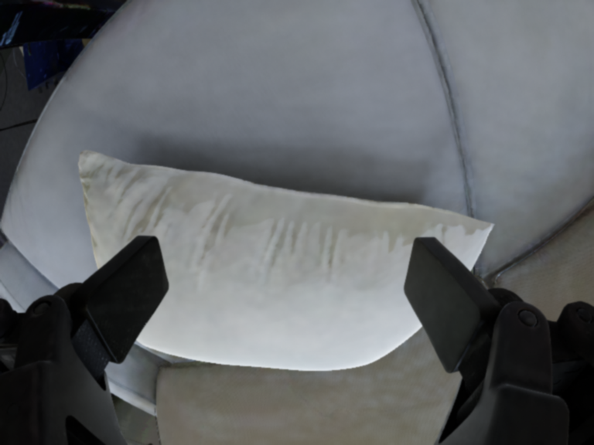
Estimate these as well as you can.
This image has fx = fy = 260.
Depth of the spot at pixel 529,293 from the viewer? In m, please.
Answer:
About 0.33 m
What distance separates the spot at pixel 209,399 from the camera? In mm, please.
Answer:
About 488 mm
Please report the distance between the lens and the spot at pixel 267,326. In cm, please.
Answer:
About 20 cm
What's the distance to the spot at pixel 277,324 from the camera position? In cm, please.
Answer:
About 20 cm
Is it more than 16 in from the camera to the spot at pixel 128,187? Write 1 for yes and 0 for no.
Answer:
0
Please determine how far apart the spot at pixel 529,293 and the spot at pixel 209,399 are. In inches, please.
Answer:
About 27 in
